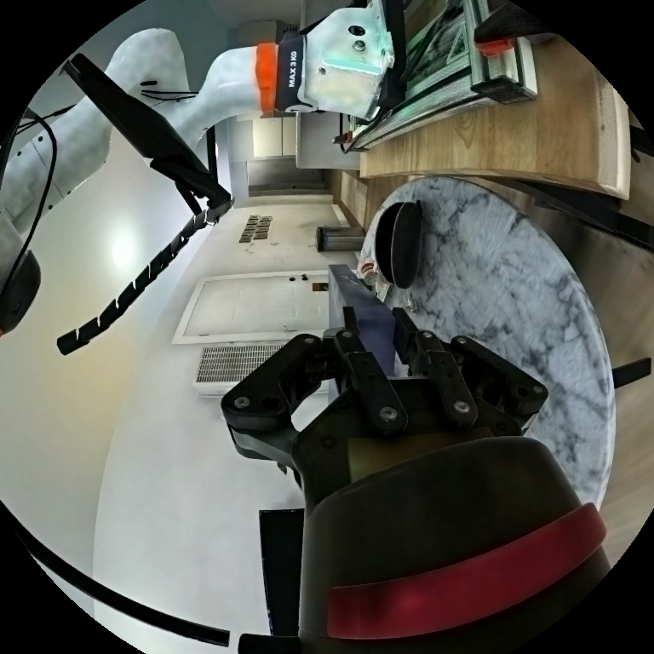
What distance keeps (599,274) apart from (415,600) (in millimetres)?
1044

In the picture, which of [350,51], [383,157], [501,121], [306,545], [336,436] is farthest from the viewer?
[383,157]

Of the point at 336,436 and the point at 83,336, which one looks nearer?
the point at 336,436

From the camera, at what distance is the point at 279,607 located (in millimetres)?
638

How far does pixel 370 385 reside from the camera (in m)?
0.084

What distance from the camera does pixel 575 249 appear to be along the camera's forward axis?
0.592m

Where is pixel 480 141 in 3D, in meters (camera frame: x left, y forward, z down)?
(-0.148, 0.171, -0.178)

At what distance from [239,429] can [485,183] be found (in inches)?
58.59

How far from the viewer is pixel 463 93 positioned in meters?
0.129

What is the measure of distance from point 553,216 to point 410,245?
33.16 inches

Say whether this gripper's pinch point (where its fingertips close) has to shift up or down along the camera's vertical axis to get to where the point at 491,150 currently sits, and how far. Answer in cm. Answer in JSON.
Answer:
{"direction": "up", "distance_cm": 15.6}

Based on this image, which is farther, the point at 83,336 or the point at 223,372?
the point at 223,372

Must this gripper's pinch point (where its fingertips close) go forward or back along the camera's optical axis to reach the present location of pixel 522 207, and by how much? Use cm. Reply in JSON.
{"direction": "forward", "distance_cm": 64.6}

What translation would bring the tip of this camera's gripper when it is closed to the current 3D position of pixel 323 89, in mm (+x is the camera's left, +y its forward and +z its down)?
(35, 64, -304)

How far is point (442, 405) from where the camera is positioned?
0.253 feet

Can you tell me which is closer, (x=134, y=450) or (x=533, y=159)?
(x=533, y=159)

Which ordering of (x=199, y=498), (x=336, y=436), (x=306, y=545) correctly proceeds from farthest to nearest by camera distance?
(x=199, y=498), (x=336, y=436), (x=306, y=545)

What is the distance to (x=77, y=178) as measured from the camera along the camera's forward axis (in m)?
0.175

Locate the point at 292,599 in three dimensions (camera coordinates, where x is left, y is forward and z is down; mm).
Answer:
(153, 675, 1208)

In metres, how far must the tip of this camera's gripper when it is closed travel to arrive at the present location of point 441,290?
0.264

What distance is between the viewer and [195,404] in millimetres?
1641

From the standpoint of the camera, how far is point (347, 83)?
22.3 centimetres

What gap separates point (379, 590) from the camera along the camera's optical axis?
2.2cm

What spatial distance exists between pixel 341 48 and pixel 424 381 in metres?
0.380

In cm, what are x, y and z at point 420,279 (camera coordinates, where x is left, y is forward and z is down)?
(-17.2, 45.0, -8.7)

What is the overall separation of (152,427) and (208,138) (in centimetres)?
179.6

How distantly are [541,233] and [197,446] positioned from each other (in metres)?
1.843
